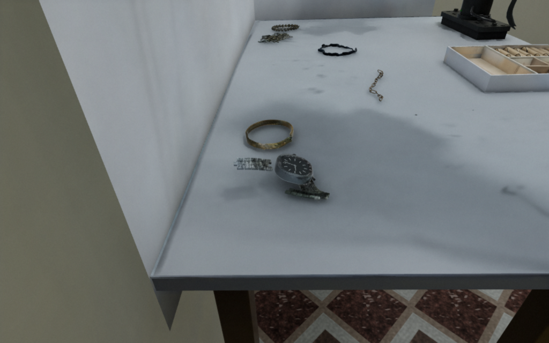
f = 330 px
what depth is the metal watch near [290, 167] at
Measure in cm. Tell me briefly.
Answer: Estimated at 30.8 centimeters.
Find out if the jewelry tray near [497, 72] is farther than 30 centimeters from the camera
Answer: Yes.
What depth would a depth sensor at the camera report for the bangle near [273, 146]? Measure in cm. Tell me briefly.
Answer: 37.1 centimeters from the camera.
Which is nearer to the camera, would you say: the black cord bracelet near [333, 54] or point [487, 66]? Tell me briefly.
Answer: Point [487, 66].
